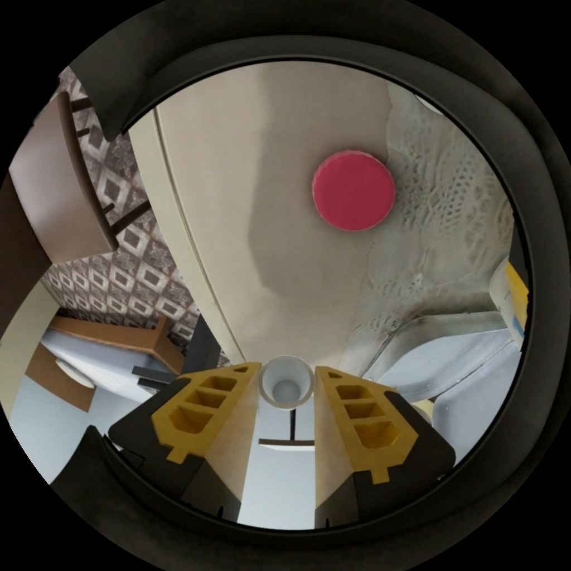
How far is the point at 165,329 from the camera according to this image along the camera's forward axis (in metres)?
1.273

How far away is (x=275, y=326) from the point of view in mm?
130

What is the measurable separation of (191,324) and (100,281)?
2.505 ft

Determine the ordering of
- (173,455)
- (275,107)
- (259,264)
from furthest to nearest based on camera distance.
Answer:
(259,264) > (275,107) > (173,455)

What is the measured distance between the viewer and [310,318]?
0.123 meters

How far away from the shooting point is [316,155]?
61 mm

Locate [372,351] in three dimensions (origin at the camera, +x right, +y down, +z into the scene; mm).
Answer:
(67, 51, 149)

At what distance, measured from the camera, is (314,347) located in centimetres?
14.6

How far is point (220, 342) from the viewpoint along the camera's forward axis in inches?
5.92

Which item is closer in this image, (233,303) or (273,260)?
(273,260)

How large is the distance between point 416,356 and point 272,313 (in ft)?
0.438

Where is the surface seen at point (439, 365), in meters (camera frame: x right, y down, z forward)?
(0.164, 0.085, 0.174)

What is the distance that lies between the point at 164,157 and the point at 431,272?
0.131m

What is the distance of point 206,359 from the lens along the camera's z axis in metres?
0.305

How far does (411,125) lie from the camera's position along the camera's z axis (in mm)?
48

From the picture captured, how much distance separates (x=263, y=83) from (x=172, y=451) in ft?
0.321

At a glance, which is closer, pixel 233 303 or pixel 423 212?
pixel 423 212
